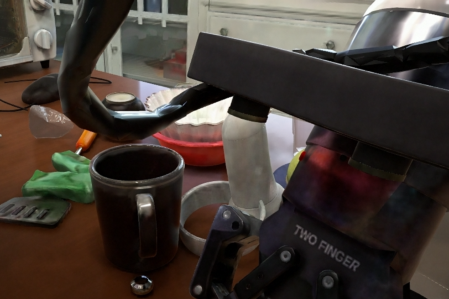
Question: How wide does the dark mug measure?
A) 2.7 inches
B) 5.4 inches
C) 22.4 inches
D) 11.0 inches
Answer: A

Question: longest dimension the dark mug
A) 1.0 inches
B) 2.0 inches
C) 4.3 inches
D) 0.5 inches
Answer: C

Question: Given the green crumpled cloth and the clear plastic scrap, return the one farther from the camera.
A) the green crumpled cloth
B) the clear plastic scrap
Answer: B

